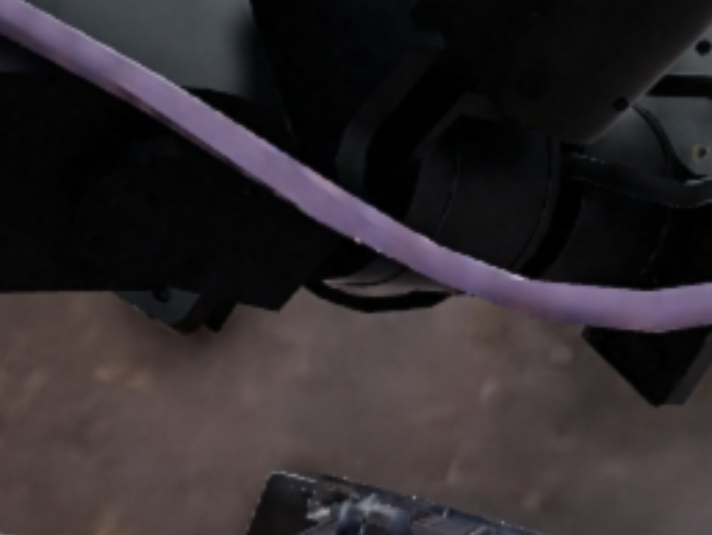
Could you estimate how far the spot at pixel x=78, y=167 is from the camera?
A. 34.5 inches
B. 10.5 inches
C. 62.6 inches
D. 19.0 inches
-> B.
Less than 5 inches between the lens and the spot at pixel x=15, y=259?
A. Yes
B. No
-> B.
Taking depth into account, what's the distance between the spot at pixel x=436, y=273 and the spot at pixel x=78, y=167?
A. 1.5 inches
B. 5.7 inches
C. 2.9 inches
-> C.
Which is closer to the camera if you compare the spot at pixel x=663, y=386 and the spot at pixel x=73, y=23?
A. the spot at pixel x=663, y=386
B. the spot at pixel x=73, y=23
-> B.
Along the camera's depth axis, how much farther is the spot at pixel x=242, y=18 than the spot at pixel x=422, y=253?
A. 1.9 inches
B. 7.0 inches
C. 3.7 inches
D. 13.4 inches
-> A.
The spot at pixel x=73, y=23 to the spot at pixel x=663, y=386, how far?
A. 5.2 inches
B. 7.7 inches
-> B.
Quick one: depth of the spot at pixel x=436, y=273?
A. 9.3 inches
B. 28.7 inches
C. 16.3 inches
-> A.
